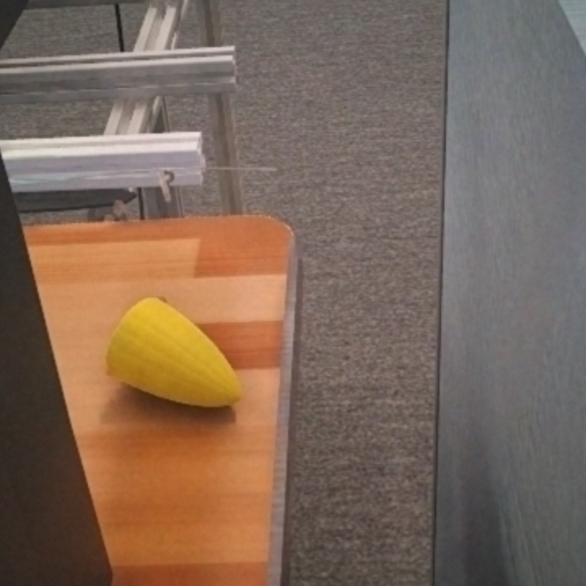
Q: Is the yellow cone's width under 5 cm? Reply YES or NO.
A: YES.
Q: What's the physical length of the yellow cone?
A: 4.7 cm.
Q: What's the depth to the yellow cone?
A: 38.5 cm.
